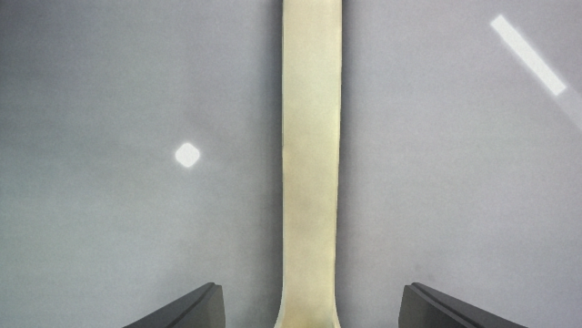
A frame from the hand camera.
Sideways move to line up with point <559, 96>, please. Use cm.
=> Should be 5.3 cm to the right.
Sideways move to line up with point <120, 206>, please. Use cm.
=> Should be 4.3 cm to the left.
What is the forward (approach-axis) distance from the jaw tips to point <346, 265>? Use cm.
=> Roughly 2.7 cm ahead of the tips.
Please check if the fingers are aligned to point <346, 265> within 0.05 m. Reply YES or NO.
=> YES.
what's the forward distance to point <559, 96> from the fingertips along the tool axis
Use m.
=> 0.037 m ahead.
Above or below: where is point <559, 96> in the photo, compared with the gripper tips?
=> Point <559, 96> appears above the gripper tips in the photo.
